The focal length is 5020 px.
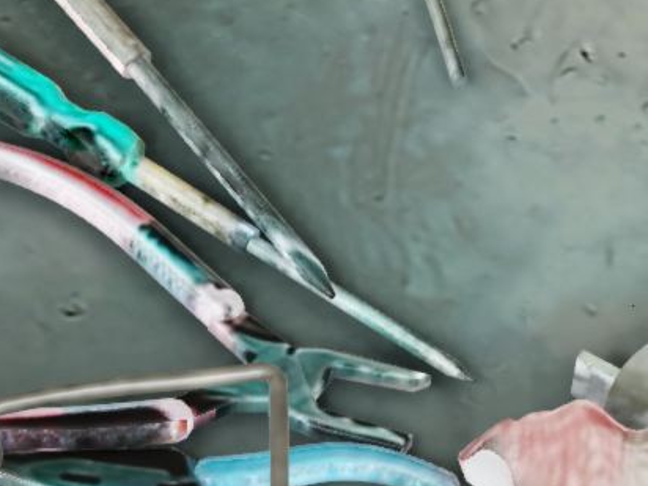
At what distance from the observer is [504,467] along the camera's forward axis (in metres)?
1.612

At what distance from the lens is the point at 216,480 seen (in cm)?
162.4

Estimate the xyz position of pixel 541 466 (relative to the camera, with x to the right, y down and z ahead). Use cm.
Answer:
(7.0, 7.1, 160.6)

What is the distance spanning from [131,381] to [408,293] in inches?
8.52

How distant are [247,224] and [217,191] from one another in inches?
1.17

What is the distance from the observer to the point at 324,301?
1.690 metres

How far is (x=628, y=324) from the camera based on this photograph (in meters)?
1.694

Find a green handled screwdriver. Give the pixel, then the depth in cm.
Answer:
(52, 117), 170.7 cm

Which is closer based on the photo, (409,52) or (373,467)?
(373,467)

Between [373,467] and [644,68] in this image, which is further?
[644,68]

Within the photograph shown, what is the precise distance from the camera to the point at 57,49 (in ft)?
5.746

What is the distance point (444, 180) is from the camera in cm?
172.8

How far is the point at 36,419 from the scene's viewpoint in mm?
1630

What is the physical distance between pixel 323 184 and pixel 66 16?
0.114 m

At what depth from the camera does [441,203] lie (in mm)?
1721

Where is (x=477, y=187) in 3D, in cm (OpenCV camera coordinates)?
(5.3, -1.9, 172.7)

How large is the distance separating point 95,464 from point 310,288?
4.17 inches
